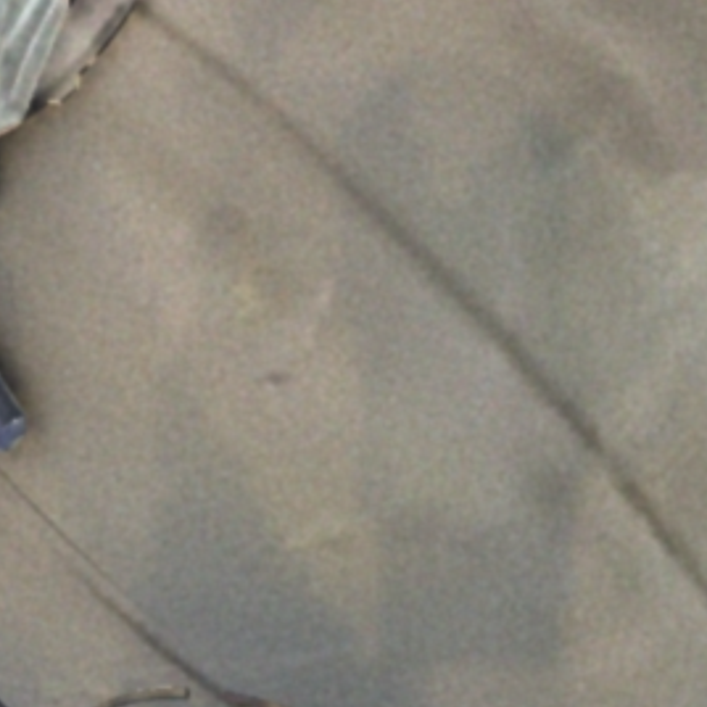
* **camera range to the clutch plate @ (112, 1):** 12.3 centimeters
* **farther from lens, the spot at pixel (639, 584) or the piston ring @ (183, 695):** The spot at pixel (639, 584)
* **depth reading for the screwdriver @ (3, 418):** 12.5 centimeters
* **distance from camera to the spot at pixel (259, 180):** 12.9 centimeters
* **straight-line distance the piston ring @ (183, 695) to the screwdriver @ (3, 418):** 9.7 centimeters
